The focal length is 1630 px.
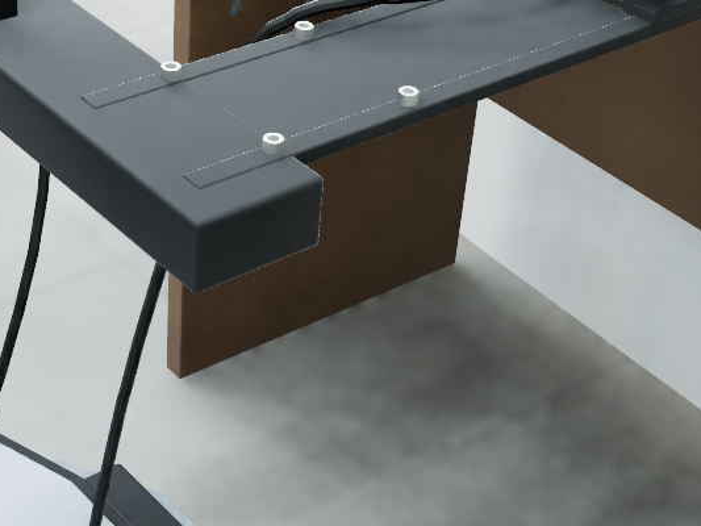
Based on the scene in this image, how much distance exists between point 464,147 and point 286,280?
0.252 m

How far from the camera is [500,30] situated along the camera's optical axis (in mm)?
731

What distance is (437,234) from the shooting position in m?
1.814

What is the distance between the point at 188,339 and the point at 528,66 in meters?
0.972

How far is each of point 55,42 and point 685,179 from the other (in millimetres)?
911

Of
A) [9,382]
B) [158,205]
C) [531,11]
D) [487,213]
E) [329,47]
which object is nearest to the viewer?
[158,205]

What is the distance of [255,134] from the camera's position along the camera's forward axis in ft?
2.097

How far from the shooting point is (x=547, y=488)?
61.60 inches

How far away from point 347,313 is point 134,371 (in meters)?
0.943

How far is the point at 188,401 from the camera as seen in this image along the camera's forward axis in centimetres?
162.7

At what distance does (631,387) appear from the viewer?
1704 millimetres

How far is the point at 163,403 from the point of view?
1.622 m

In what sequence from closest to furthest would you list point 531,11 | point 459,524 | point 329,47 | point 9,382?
point 329,47 < point 531,11 < point 459,524 < point 9,382

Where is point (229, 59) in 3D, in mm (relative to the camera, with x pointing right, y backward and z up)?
(-51, -687, 85)

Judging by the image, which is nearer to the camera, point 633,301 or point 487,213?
point 633,301

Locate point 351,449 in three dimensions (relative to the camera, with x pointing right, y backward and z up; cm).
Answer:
(0.1, -158.8, -18.1)

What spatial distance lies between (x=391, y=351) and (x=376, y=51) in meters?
1.032

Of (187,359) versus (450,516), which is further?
(187,359)

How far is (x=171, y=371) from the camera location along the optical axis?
1.661 m

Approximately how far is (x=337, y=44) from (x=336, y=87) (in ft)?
0.128

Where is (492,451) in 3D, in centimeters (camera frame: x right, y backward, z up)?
(13.9, -160.2, -18.5)

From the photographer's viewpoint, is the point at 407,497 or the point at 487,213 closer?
the point at 407,497

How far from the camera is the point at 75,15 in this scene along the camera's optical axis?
71.0 centimetres
